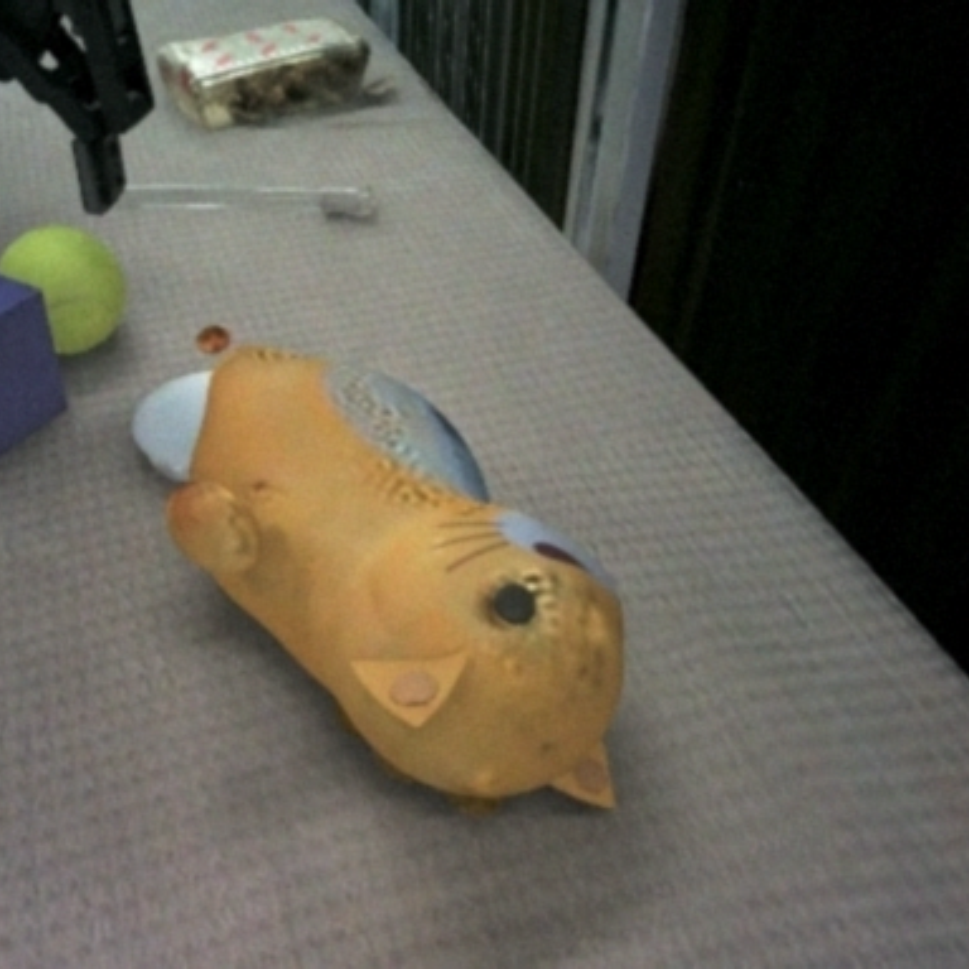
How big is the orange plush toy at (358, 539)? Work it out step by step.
Real size ≈ 20.2 cm
Endpoints: (207, 396), (610, 779)
Apparent size = √((610 - 207)² + (779 - 396)²) = 556 px
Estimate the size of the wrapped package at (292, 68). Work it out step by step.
Real size ≈ 15.7 cm
Endpoints: (167, 91), (370, 54)
Apparent size = √((370 - 167)² + (91 - 54)²) = 206 px
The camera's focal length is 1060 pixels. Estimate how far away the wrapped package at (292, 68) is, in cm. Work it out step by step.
Distance from the camera = focal length · real size / apparent size = 1060 · 15.7 / 206 = 80.8 cm
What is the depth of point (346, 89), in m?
0.814
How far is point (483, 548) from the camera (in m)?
0.339
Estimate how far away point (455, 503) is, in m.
0.369
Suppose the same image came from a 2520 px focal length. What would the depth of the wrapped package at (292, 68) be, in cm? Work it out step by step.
Distance from the camera = focal length · real size / apparent size = 2520 · 15.7 / 206 = 192.1 cm
